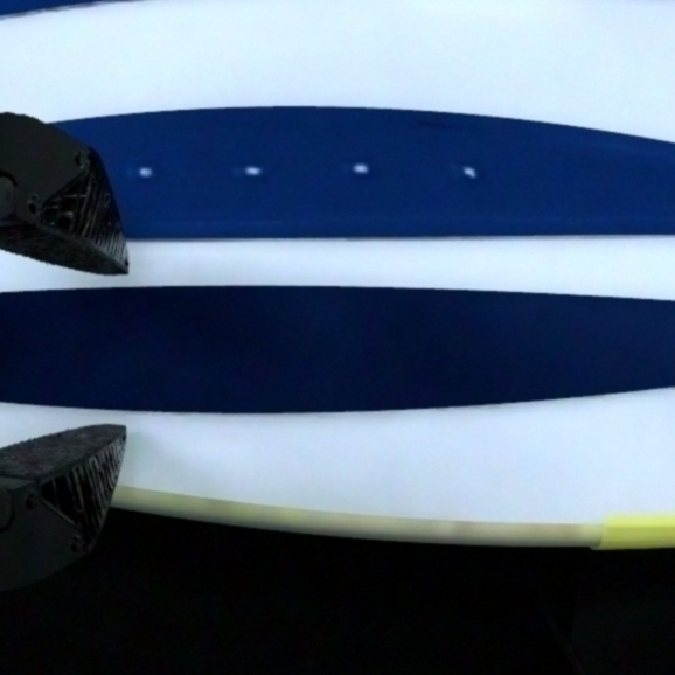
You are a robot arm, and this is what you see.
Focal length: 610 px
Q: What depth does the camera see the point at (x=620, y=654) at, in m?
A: 0.651 m
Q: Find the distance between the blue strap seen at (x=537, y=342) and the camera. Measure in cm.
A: 19.4 cm
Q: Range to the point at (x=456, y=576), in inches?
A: 37.1 in
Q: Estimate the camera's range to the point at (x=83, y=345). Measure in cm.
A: 19.8 cm
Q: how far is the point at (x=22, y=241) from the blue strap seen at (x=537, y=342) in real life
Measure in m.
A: 0.157 m
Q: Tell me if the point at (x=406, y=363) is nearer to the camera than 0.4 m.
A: yes
